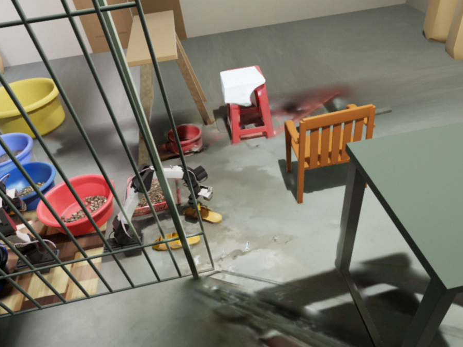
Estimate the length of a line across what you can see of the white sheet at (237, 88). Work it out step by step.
Actual size: about 27.4 cm
Edge pixels: (222, 91), (261, 84)
Size in pixels = sqrt((261 - 222)^2 + (91 - 84)^2) = 40 px
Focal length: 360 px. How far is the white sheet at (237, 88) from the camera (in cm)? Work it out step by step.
Distance = focal length * actual size / size in pixels = 360 * 27.4 / 40 = 246.6 cm
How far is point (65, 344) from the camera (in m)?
1.652
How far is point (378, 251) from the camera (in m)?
1.873
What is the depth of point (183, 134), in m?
2.771
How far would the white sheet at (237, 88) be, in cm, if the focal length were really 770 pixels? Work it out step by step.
Distance = focal length * actual size / size in pixels = 770 * 27.4 / 40 = 527.5 cm
